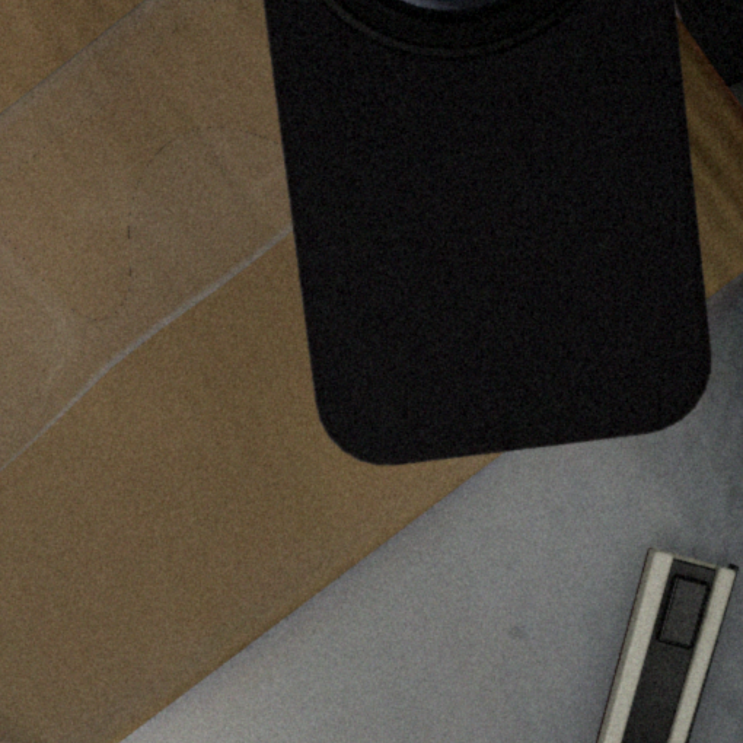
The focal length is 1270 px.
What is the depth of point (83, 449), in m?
0.291
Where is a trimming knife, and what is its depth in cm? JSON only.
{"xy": [641, 724], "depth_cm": 29.1}
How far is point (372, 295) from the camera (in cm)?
14.2
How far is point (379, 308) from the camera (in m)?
0.142
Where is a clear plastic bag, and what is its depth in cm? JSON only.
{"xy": [2, 277], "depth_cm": 26.3}
